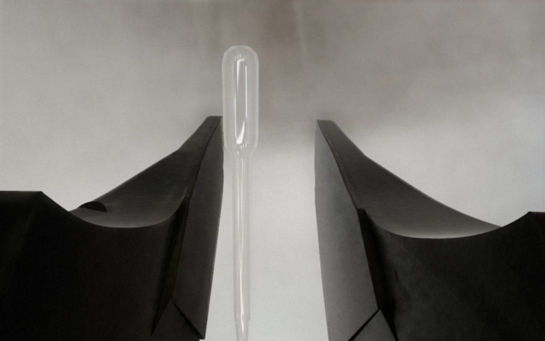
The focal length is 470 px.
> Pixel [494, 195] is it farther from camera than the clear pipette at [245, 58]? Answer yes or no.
Yes
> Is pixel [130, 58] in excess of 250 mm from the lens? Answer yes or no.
No
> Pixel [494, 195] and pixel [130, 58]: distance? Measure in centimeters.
14.8 cm
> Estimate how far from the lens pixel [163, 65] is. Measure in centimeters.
16.6 cm
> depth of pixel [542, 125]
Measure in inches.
7.0 in
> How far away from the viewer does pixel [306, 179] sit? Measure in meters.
0.184 m
